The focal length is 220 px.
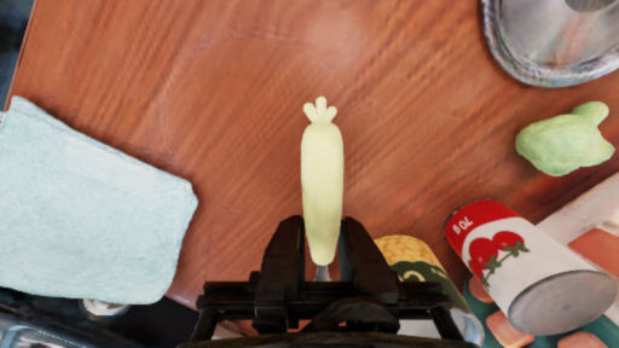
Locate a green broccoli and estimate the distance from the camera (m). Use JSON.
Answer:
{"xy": [578, 133], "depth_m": 0.102}

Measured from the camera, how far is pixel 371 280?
0.288ft

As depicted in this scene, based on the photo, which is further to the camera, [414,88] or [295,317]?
[414,88]

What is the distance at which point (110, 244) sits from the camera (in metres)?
0.148

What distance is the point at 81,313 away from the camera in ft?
0.501

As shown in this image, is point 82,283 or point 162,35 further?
point 82,283

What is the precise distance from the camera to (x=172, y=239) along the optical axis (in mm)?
156

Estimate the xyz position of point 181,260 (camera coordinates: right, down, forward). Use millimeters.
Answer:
(-100, 68, 176)

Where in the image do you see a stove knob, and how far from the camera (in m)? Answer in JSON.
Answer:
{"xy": [97, 303], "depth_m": 0.150}

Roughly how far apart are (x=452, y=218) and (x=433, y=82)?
0.091 m

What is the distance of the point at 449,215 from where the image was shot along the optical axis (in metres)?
0.157

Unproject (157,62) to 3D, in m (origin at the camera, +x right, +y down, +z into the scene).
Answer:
(-0.078, -0.058, 0.116)

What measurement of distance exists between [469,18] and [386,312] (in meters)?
0.135

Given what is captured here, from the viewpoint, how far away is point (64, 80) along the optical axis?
12.0 cm

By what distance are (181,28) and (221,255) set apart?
149 mm

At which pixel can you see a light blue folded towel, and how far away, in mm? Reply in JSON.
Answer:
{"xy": [63, 212], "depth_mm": 138}

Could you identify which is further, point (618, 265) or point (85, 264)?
point (85, 264)

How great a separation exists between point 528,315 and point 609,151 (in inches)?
3.38

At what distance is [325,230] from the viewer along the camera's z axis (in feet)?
0.386

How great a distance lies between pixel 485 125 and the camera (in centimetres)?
12.9
